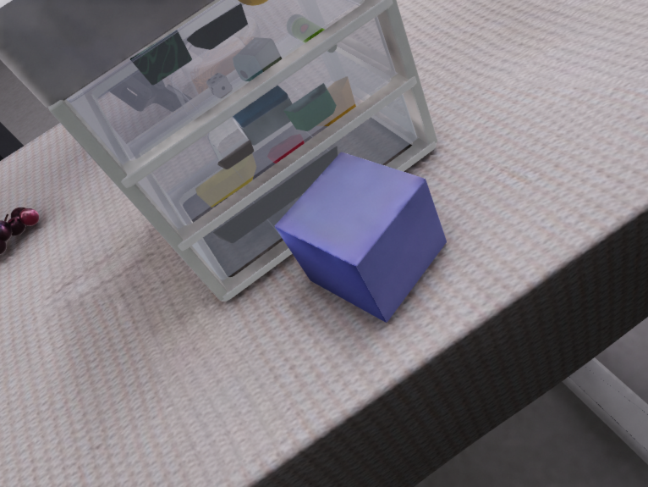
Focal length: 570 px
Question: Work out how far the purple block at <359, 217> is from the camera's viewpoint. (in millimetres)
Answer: 341 mm from the camera.

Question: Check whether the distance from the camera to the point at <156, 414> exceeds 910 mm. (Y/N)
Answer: N

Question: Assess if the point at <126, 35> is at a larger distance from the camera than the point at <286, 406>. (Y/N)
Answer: N

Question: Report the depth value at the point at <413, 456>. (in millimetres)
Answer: It's roughly 402 mm from the lens.

